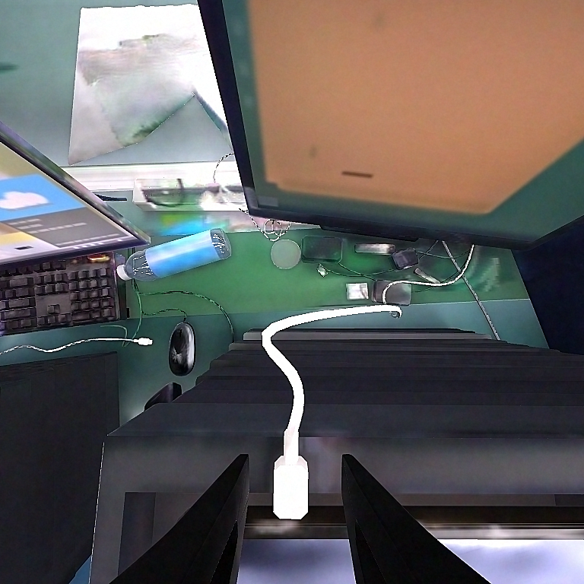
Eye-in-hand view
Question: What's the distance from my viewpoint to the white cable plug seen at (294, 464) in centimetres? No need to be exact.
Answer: 8 cm.

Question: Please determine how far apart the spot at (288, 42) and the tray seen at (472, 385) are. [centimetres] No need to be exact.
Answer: 31 cm.

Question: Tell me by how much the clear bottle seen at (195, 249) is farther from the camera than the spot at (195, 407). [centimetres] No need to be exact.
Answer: 29 cm.

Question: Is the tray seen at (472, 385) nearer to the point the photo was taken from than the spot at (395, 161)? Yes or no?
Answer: Yes.

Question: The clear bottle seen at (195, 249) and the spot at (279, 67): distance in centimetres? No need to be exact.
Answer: 30 cm.

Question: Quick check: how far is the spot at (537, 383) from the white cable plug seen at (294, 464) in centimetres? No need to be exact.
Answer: 21 cm.

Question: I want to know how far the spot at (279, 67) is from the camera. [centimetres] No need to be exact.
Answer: 19 cm.

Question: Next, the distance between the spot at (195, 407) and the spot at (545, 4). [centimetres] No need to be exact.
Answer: 33 cm.

